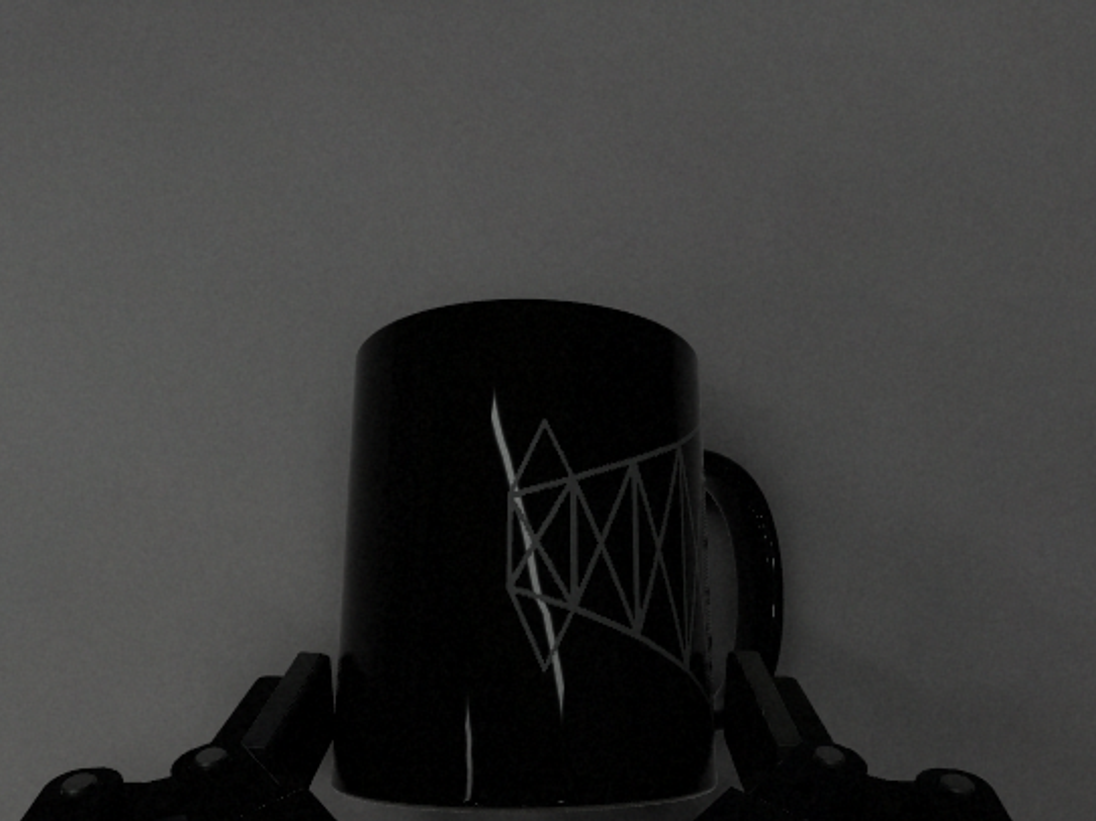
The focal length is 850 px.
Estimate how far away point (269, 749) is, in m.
0.145
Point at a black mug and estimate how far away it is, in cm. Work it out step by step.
Location: (492, 607)
Edges: (550, 812), (579, 303)
Apparent size = √((579 − 550)² + (812 − 303)²) = 510 px
True size ≈ 9.5 cm
Distance = focal length × true size ÷ apparent size = 850 × 9.5 ÷ 510 = 15.8 cm
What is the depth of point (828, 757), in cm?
13.7
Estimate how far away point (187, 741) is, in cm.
21.7
